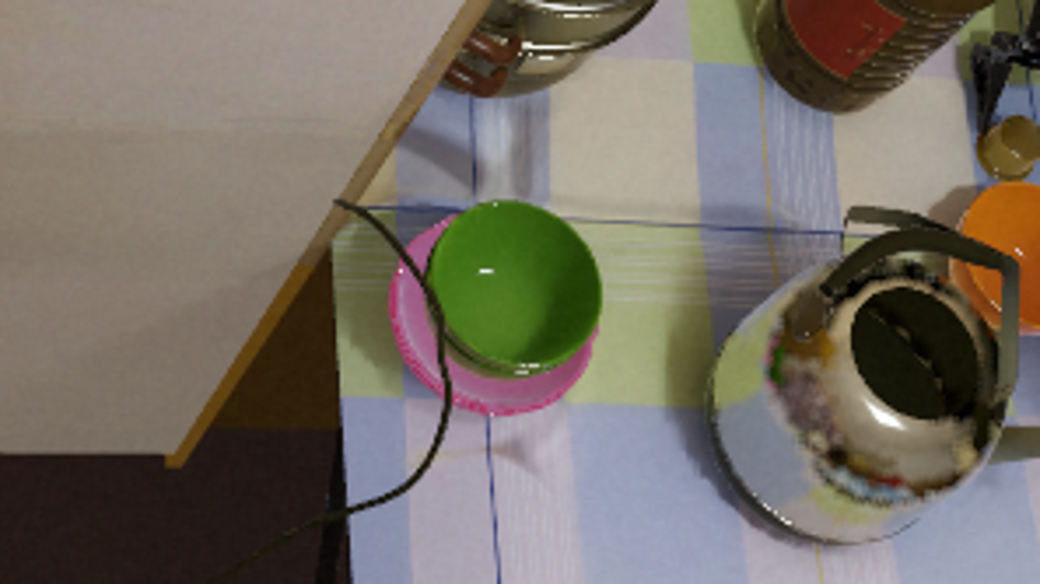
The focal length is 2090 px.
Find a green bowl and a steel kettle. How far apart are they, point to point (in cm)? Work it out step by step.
Green bowl: at (505, 292), depth ≈ 179.9 cm
Steel kettle: at (898, 379), depth ≈ 192.6 cm
Difference in the image plane ≈ 37.3 cm
Depth difference = 192.6 − 179.9 = 12.7 cm
Distance = √(difference in the image plane² + depth difference²) = √(37.3² + 12.7²) = 39.4 cm
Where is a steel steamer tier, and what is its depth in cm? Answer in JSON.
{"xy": [505, 22], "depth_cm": 175.3}
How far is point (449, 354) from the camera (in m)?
1.725
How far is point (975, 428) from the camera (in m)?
1.706
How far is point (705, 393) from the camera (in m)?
1.849
